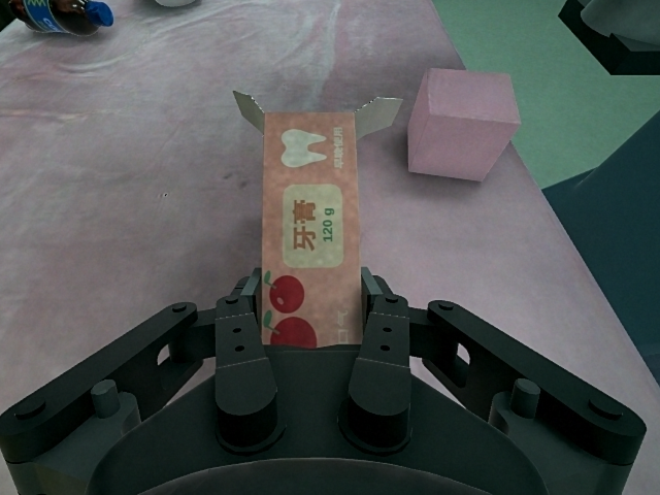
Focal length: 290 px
The depth of the pink cube block at pixel (446, 114) is 9.4 inches.
The depth of the toothpaste box at pixel (327, 194) is 5.5 inches.
The depth of the surface at (38, 447) is 2.2 inches.
The depth of the surface at (123, 248) is 9.1 inches.
The depth of the surface at (602, 324) is 8.6 inches.
The depth of the surface at (571, 292) is 9.1 inches.
The estimated distance from the surface at (571, 292) to the surface at (602, 324) is 1.0 inches.
